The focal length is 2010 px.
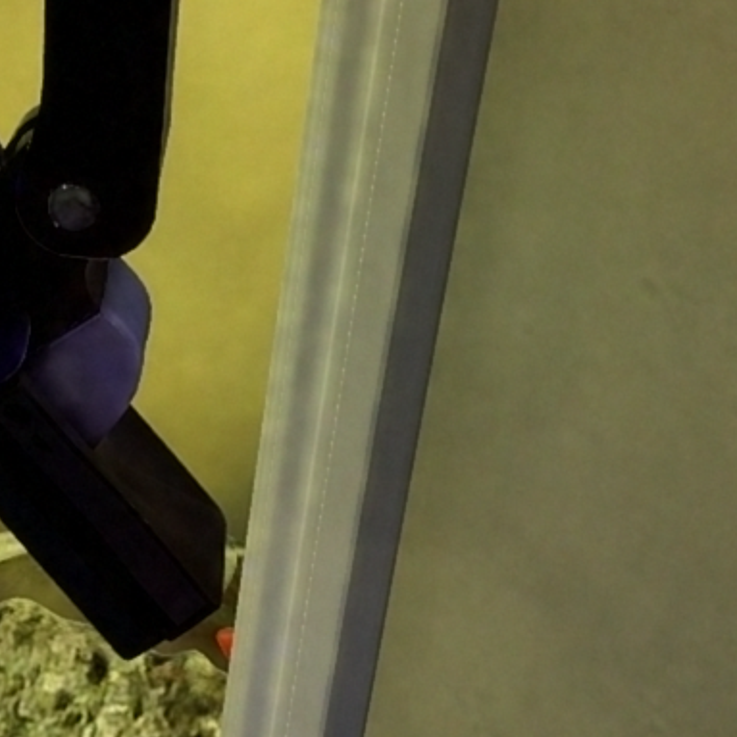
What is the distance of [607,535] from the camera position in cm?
48.4

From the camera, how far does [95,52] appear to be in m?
0.192

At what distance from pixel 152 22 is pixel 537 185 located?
0.986 ft

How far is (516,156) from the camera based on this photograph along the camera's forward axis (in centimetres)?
49.0

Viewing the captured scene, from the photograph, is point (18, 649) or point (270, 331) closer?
point (18, 649)

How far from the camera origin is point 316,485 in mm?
566

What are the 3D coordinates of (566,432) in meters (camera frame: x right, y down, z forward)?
(0.048, 0.015, 0.491)

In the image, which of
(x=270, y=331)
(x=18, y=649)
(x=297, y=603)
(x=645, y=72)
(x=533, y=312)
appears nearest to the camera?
(x=645, y=72)

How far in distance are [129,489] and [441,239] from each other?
0.297 meters

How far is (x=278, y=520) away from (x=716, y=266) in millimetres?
197

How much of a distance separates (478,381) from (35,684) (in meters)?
1.113

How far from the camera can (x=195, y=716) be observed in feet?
5.118

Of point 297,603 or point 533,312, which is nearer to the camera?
point 533,312

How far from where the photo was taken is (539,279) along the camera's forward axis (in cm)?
49.0

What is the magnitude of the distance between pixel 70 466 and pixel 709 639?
271 millimetres

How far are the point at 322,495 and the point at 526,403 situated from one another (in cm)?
8.6

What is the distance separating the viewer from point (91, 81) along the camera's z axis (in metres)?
0.194

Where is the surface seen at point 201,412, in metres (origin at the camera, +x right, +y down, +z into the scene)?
(-0.152, 0.040, 1.818)

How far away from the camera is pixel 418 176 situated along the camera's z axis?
19.65 inches

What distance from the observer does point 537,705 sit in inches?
20.40

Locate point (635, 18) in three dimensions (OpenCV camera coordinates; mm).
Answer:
(59, -77, 448)

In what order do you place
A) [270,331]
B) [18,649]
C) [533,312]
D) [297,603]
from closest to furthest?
1. [533,312]
2. [297,603]
3. [18,649]
4. [270,331]

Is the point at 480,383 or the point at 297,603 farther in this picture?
the point at 297,603
